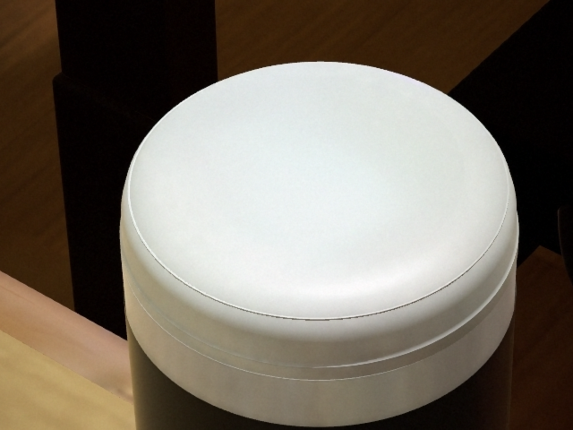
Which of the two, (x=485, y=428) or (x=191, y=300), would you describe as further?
(x=485, y=428)

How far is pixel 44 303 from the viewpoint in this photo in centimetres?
81.3

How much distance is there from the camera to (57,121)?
1.379 m

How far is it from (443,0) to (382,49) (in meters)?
0.084

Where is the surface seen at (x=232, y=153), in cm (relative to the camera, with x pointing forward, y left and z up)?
(53.3, 1.1, 1.3)

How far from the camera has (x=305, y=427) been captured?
51.8 centimetres

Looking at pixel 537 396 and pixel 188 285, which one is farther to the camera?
pixel 537 396

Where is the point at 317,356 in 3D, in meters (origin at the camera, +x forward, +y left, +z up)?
(0.505, -0.006, -0.028)

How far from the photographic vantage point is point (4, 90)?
2069 mm

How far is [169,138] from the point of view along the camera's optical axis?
21.09 inches

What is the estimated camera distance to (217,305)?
1.656 feet

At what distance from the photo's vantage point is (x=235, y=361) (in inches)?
20.08

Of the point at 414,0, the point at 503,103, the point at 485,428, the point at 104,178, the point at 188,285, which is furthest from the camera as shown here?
the point at 414,0

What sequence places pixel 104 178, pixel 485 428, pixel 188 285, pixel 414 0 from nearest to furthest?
pixel 188 285, pixel 485 428, pixel 104 178, pixel 414 0

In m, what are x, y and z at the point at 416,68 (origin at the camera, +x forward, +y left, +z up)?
(2.085, -0.107, 0.120)

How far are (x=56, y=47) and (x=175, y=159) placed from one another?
1.593 m

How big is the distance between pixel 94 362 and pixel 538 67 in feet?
3.395

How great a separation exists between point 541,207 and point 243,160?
1239mm

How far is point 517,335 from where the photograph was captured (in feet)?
6.102

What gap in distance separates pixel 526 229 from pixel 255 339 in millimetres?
1287

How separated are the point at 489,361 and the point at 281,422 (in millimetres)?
47

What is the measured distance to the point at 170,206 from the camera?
520 millimetres

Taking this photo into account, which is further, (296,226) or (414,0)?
(414,0)
